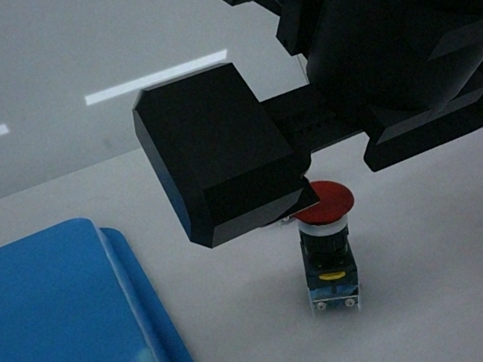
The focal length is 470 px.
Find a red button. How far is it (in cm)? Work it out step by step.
Pixel: (332, 267)
Endpoints: (320, 180), (329, 306)
Span in pixels = sqrt((329 - 320)**2 + (306 - 180)**2) = 126 px
True span ~ 8.1 cm
Distance from the camera = focal length * true span / span in pixels = 470 * 8.1 / 126 = 30.2 cm
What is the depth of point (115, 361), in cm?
25.7
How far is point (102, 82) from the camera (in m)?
0.608
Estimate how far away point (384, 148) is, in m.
0.255
